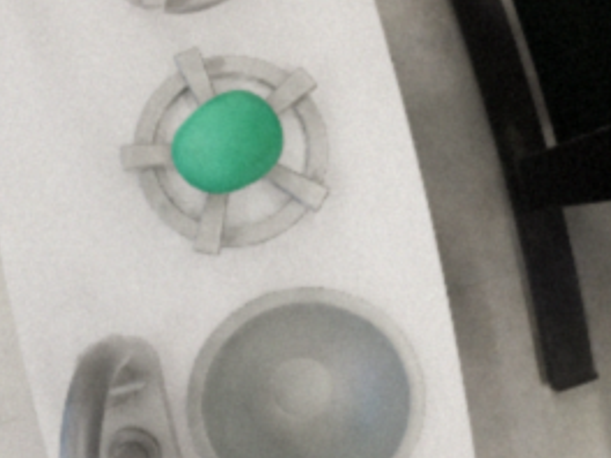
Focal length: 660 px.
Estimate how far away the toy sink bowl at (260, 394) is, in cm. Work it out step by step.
Physical size ~ 16.6 cm
Edges: (185, 402), (425, 402)
Size in pixels = 425 - 185 = 240 px
Depth = focal length * physical size / size in pixels = 660 * 16.6 / 240 = 45.7 cm
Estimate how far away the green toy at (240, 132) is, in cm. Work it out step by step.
Physical size ~ 6.8 cm
Edges: (188, 184), (269, 104)
Size in pixels = sqrt((269 - 188)**2 + (184 - 104)**2) = 114 px
Depth = focal length * physical size / size in pixels = 660 * 6.8 / 114 = 39.4 cm
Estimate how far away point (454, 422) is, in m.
0.436
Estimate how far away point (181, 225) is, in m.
0.439
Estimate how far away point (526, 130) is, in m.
0.843
